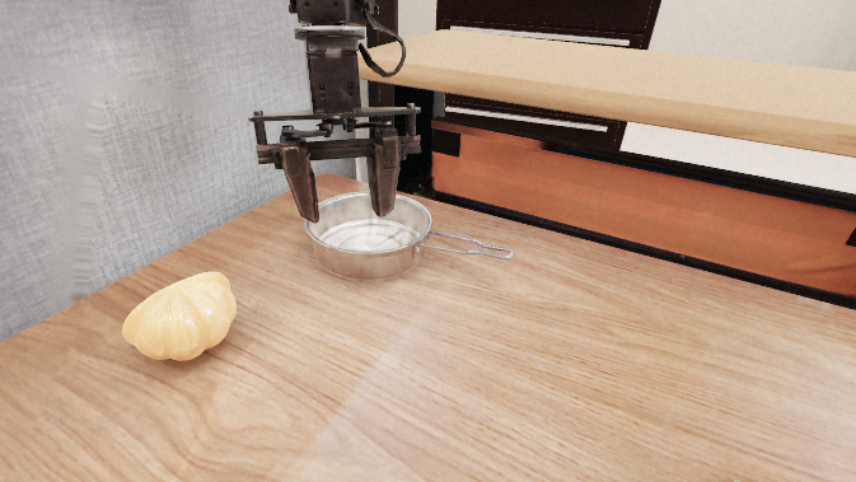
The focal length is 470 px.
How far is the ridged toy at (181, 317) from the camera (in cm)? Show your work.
True size ≈ 4.3 cm
Opposite edges: (164, 288), (202, 353)
Size in the image = √((202 − 164)² + (353 − 288)²) = 75 px
Depth = focal length × true size / size in the image = 470 × 4.3 / 75 = 26.9 cm
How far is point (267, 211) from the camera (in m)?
0.436
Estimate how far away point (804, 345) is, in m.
0.307
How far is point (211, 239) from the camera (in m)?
0.393
